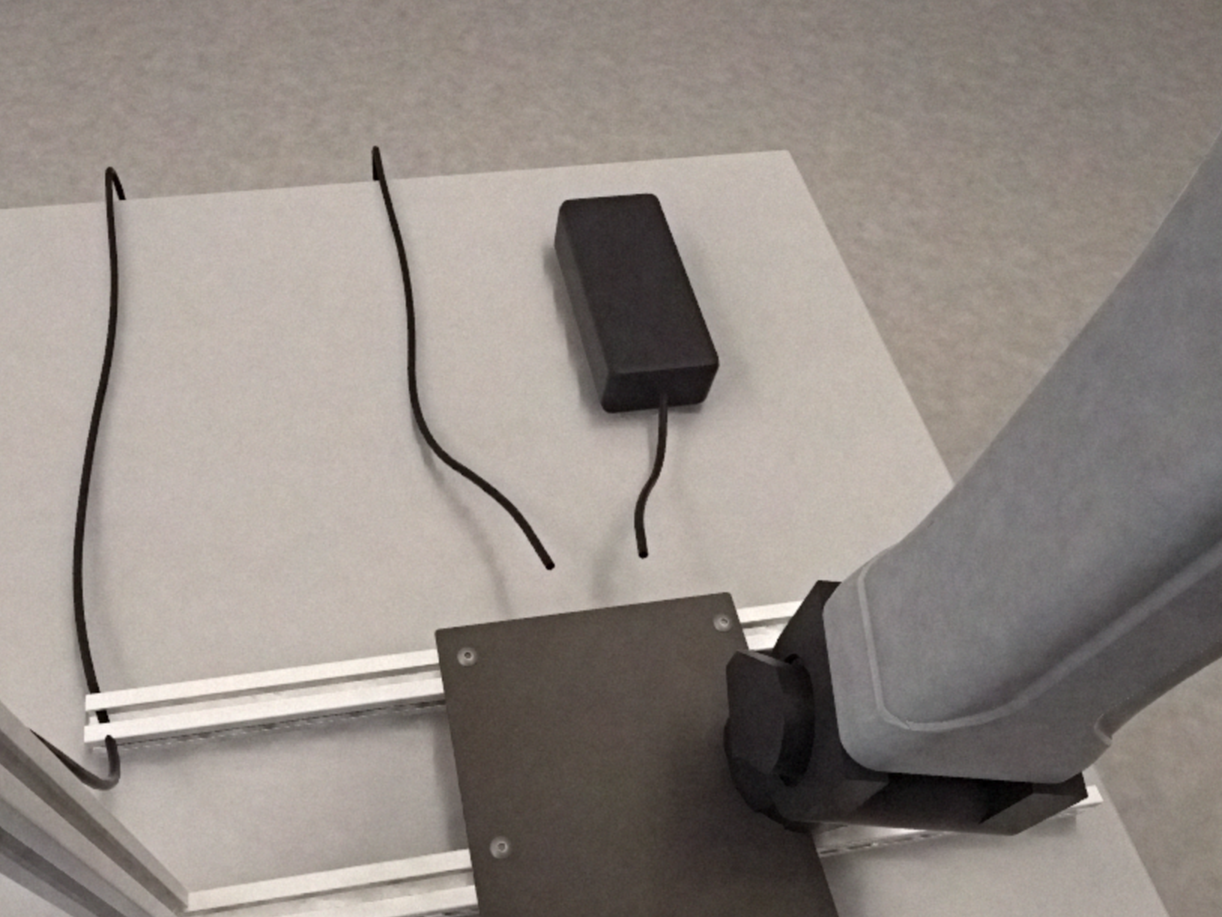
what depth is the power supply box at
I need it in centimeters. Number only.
48.7
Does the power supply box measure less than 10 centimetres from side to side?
Yes
